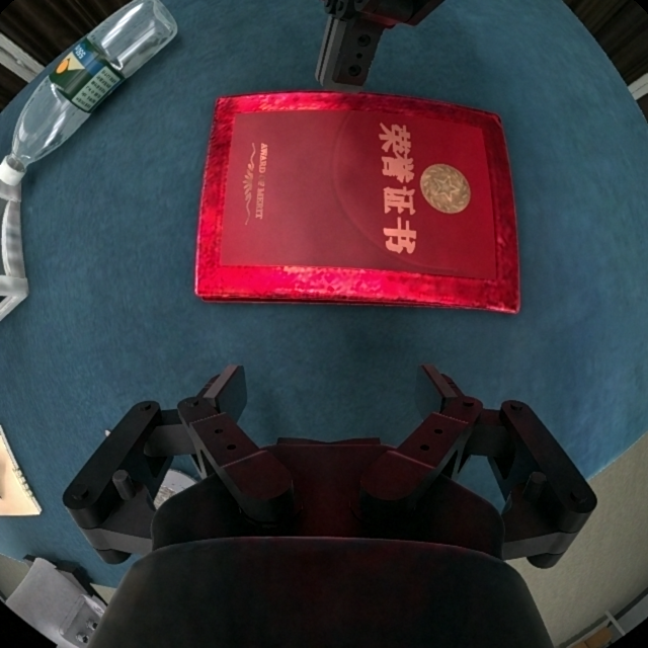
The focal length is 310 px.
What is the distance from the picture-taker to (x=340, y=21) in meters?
0.09

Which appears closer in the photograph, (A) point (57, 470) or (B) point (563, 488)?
(B) point (563, 488)

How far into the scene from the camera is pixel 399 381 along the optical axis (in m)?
0.20

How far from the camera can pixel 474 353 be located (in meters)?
0.20

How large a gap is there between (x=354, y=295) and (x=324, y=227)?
0.05 meters

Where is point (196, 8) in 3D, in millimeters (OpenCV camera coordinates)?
(-133, -329, 181)

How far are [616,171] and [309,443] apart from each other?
35.9 cm

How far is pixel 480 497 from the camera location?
2.35 inches

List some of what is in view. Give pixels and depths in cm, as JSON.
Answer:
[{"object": "clear plastic bottle", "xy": [55, 116], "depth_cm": 15.1}, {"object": "certificate folder", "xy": [365, 196], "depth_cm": 18.1}]

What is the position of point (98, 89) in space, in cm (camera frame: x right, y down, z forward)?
(-19.9, -20.7, 16.4)

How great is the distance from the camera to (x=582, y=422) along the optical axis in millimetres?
198

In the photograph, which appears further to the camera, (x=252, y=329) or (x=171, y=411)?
(x=252, y=329)

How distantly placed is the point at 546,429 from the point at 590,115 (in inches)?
12.93

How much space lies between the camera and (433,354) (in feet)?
0.65

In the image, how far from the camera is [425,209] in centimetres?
18.0

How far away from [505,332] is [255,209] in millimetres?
191

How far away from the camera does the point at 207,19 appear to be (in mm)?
182
